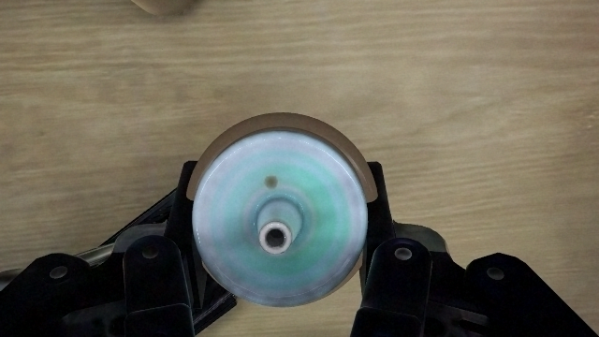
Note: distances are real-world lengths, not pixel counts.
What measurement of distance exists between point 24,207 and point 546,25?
37.2cm

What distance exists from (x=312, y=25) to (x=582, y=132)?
196 millimetres

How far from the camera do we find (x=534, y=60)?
440mm

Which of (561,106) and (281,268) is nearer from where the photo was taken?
(281,268)

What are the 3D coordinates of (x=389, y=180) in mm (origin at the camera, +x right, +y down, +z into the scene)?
(61, 8, 446)

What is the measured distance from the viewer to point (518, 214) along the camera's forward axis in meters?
0.447

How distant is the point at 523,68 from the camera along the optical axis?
441 millimetres

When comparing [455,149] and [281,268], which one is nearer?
[281,268]

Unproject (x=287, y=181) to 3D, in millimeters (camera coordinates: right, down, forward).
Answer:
(-3, 3, 147)

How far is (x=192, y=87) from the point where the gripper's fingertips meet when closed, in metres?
0.271

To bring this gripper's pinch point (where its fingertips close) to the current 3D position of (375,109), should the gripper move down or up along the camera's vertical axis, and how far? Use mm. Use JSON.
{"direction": "up", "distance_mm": 44}

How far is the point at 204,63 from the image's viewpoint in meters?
0.441

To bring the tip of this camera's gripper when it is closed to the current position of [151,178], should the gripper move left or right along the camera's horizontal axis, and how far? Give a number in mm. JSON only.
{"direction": "left", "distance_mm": 96}

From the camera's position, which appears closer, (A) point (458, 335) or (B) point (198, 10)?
(A) point (458, 335)

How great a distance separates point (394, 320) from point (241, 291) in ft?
0.141

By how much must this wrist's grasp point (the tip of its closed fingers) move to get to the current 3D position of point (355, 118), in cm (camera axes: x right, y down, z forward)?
(4.2, -3.9, 25.7)

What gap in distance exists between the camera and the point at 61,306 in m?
0.130

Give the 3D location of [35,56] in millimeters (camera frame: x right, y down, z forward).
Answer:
(-177, -75, 441)

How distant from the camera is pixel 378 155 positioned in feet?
1.458

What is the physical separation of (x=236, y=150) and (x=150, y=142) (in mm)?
311

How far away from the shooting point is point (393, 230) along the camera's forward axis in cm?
15.3

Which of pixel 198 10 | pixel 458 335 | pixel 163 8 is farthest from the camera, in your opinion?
pixel 198 10

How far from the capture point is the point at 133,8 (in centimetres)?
43.9

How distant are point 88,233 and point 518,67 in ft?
1.022

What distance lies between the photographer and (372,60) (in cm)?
44.1

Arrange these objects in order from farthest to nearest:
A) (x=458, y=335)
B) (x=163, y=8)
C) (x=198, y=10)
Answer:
(x=198, y=10), (x=163, y=8), (x=458, y=335)

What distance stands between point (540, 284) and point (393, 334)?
0.119ft
